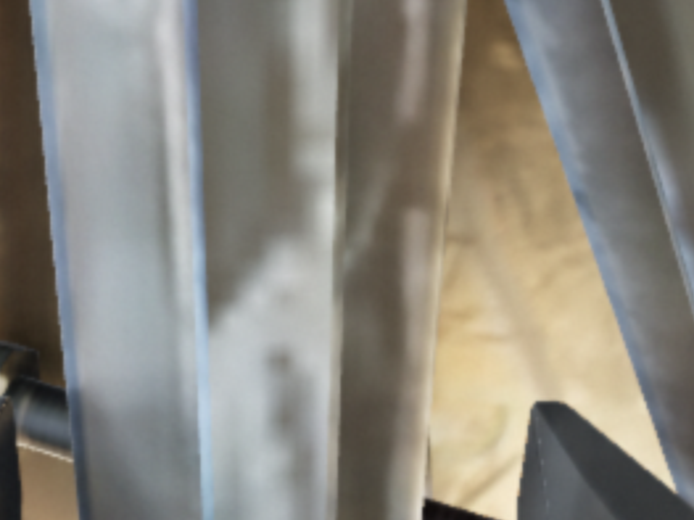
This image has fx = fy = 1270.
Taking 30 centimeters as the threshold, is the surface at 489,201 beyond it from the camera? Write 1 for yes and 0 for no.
0
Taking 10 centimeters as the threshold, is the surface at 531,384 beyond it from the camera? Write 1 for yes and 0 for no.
1
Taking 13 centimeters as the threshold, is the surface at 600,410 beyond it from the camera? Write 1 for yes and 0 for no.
1
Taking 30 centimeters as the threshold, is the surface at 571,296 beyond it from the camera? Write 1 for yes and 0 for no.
0
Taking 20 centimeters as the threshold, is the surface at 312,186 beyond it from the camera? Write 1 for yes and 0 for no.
0
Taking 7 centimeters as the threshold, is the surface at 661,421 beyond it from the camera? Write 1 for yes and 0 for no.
1
